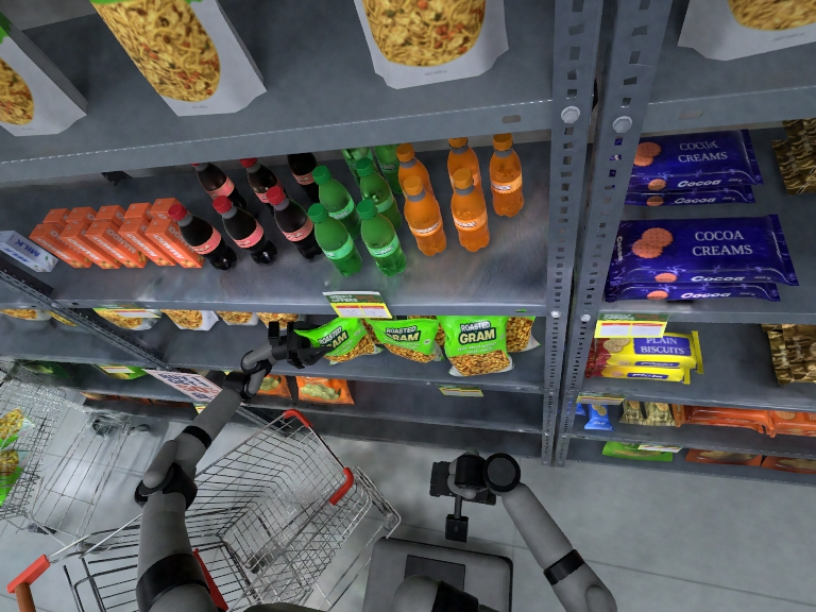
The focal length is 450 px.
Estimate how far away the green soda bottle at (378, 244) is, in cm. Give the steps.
True size: about 5.3 cm
Opposite edges: (368, 249), (397, 235)
Apparent size = sqrt((397 - 368)^2 + (249 - 235)^2) = 32 px
Depth = focal length * true size / apparent size = 450 * 5.3 / 32 = 74.5 cm
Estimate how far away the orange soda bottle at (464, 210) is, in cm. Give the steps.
True size: about 5.3 cm
Opposite edges: (452, 212), (485, 207)
Apparent size = sqrt((485 - 452)^2 + (212 - 207)^2) = 33 px
Depth = focal length * true size / apparent size = 450 * 5.3 / 33 = 72.3 cm
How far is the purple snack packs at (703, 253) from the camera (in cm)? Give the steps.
True size: about 9.8 cm
Opposite edges: (703, 218), (703, 282)
Apparent size = 282 - 218 = 64 px
Depth = focal length * true size / apparent size = 450 * 9.8 / 64 = 68.9 cm
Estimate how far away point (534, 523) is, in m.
0.717
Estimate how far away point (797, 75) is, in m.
0.375
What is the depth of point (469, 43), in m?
0.423
